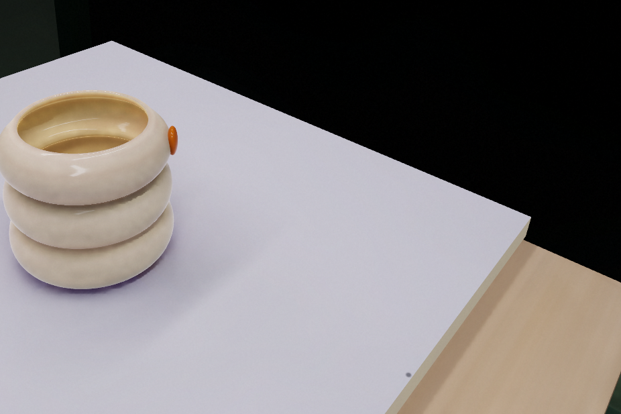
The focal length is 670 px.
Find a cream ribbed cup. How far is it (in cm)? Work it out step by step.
Position in the image: (102, 232)
Opposite edges: (86, 89), (86, 289)
Apparent span = 289 − 89 = 200 px
Physical span ≈ 13.1 cm
Depth = focal length × physical span ÷ apparent span = 670 × 13.1 ÷ 200 = 43.9 cm
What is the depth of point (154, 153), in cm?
40.9
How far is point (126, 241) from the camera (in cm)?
42.0
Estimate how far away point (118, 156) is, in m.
0.39
